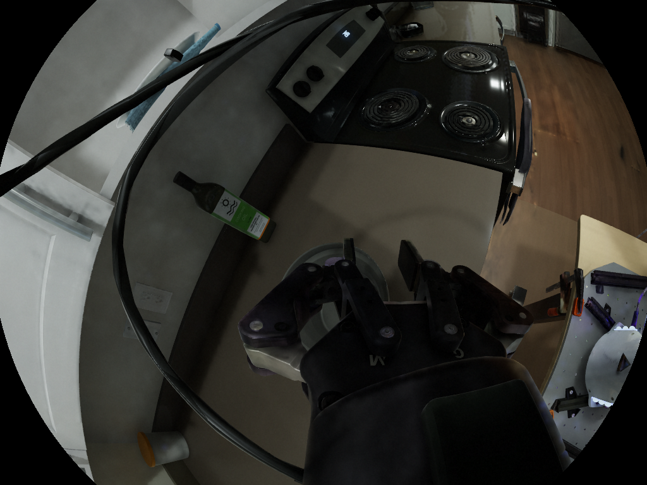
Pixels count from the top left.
I'd like to know the distance between the spot at pixel 431,25 and the white tub @ 163,442.
A: 2270 mm
B: 3936 mm
A
How far from the camera would you say the white tub @ 163,442 is?
A: 1001 mm
B: 217 mm
C: 2153 mm
D: 466 mm
D
So how far is the spot at pixel 301,194 from the dark bottle @ 251,219?
A: 414 mm
B: 173 mm
C: 267 mm
B
Estimate depth: the spot at pixel 372,30.
A: 88 mm
B: 327 mm
C: 630 mm
D: 169 mm
C
What's the additional depth of the spot at pixel 431,25 compared with the spot at pixel 293,436?
A: 1173 mm
B: 322 mm
C: 615 mm
D: 169 mm
B
Judging by depth only, is the spot at pixel 301,194 nearer to the viewer than the spot at pixel 311,362?
A: Yes
B: No
B
